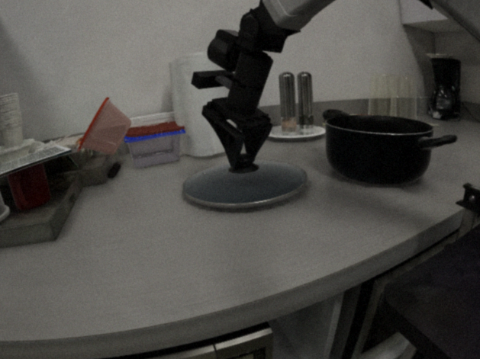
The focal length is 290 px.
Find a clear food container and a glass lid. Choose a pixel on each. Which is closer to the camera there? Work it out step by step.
Clear food container: pixel (150, 148), depth ≈ 73.3 cm
Glass lid: pixel (243, 185), depth ≈ 48.5 cm
Depths: 48.5 < 73.3
Closer to the camera: glass lid
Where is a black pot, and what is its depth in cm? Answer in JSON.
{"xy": [371, 143], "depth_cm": 46.1}
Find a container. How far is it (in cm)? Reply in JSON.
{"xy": [158, 120], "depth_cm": 89.0}
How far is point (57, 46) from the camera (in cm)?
78.0
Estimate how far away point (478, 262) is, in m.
0.190
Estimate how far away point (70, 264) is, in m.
0.337
